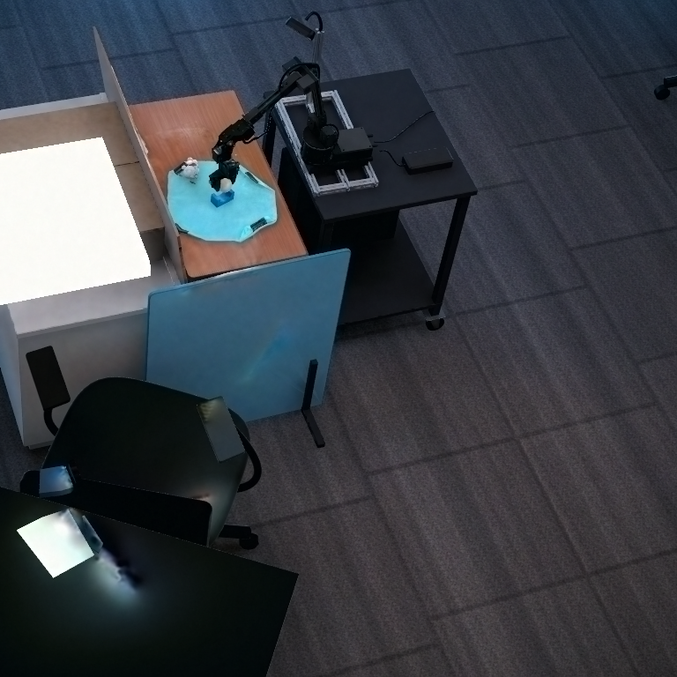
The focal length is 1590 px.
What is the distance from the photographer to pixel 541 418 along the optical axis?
16.158 feet

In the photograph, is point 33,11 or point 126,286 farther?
point 33,11

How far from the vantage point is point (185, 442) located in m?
4.17

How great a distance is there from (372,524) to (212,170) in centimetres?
111.5

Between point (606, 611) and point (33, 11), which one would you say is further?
point (33, 11)

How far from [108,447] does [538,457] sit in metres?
1.39

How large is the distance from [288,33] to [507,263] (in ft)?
4.25

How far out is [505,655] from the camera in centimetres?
439.5

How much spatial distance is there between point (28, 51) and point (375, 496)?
85.23 inches

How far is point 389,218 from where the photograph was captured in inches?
197.94

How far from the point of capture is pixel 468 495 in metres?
4.71

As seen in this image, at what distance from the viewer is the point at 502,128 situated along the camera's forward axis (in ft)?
18.78

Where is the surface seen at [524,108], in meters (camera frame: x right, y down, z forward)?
(0.680, -0.838, 5.802)

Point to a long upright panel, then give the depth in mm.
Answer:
[114, 86], 4443 mm

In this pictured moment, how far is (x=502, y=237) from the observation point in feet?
17.67

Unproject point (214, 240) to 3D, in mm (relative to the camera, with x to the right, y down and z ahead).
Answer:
(-333, -265, 4282)

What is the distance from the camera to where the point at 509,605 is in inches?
177.02
